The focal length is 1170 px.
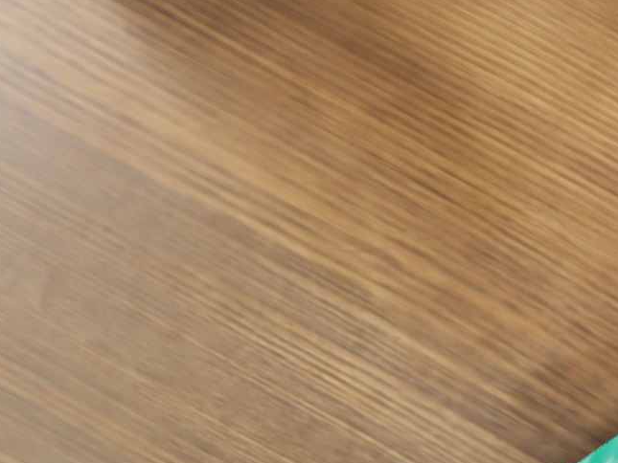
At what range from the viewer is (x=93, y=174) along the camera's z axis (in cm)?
29.3

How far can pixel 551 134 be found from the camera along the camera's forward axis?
0.296 m

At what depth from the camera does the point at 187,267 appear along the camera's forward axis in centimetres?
29.5

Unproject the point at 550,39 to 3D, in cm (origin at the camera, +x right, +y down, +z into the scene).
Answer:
(6.1, -4.8, 29.5)

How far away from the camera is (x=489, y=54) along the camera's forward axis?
29.4 cm

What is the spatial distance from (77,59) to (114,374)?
0.080 m

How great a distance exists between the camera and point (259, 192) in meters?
0.295

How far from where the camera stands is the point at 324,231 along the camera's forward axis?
0.295 m

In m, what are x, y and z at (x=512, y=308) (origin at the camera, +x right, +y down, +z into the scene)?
(0.051, 0.019, 0.297)

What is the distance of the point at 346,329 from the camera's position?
29.7cm

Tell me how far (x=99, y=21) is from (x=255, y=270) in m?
0.074

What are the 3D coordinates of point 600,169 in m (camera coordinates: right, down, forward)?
(0.074, -0.016, 0.296)

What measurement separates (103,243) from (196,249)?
2.4 cm

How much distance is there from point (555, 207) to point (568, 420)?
0.178 feet

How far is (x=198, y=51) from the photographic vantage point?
0.293m

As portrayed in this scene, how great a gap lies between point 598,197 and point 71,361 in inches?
5.49

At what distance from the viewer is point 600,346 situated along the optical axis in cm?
29.8

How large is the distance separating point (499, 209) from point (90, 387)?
0.113 meters
